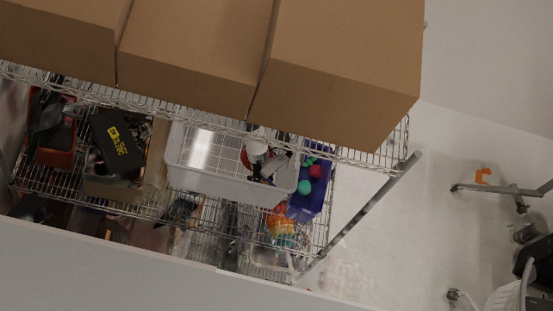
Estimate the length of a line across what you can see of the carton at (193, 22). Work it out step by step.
True size ~ 37.8 cm
Edges: (131, 7), (265, 41)
Apparent size = sqrt((265 - 131)**2 + (41 - 7)**2) = 138 px
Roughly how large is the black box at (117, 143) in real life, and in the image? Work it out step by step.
True size ~ 25.1 cm
Edges: (105, 112), (127, 170)
Apparent size = sqrt((127 - 105)**2 + (170 - 112)**2) = 62 px
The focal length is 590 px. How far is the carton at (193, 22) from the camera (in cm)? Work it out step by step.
Depth = focal length * true size / apparent size = 590 * 37.8 / 138 = 161.6 cm
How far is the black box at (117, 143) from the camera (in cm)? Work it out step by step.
Depth = focal length * true size / apparent size = 590 * 25.1 / 62 = 238.9 cm
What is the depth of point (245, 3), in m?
1.697
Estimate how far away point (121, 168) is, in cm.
223.6
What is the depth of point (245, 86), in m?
1.595
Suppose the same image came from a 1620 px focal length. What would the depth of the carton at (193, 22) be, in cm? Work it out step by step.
Depth = focal length * true size / apparent size = 1620 * 37.8 / 138 = 443.7 cm
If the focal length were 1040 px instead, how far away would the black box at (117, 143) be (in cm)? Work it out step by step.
Depth = focal length * true size / apparent size = 1040 * 25.1 / 62 = 421.0 cm
